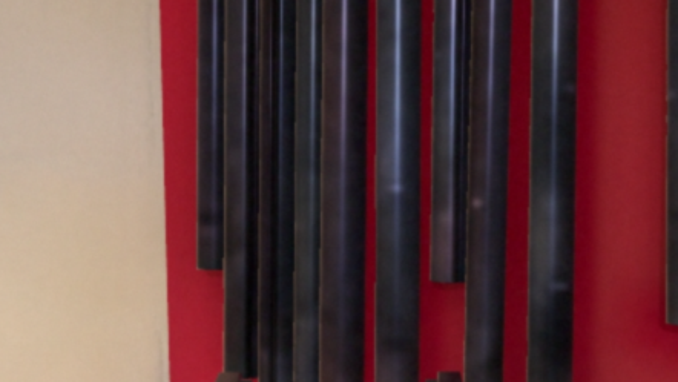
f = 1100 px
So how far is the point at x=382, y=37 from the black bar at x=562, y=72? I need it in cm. I'd say 5.0cm.
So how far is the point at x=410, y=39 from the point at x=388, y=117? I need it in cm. I'd say 2.1cm.
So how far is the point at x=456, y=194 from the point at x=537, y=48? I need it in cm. I'd say 4.2cm.
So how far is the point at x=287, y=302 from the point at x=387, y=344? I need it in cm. I'd say 3.6cm.
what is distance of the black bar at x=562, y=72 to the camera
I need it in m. Close to 0.255m.
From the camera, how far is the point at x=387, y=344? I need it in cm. Roughly 28.1cm from the viewpoint.
